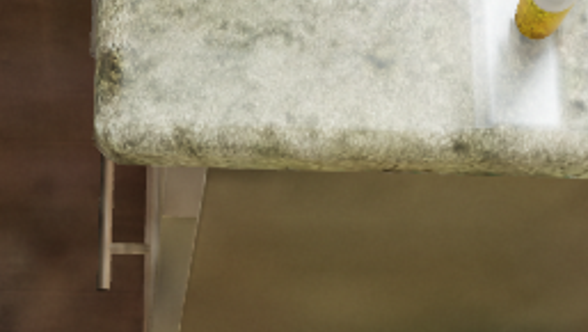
- Is the surface at (342,285) out past 200 cm from the camera? True or false?
= False.
- Tell me how far into the scene the surface at (191,301) sits, measured from the camera. (Unit: cm) Number only.
= 100.6
- In terms of distance from the camera, does the surface at (403,310) exceed the surface at (44,179)? True or false?
= False.
- Which is the closer of the two, the surface at (88,145) or the surface at (241,264)?
= surface at (241,264)
- please estimate depth for the surface at (557,285)
(Unit: cm) Number only.
= 97.7
- Distance, the surface at (88,145) to the surface at (403,310), in cm? Number only.
= 60.9
- Distance from the surface at (44,179) to the surface at (241,264), in cm? Number only.
= 65.4
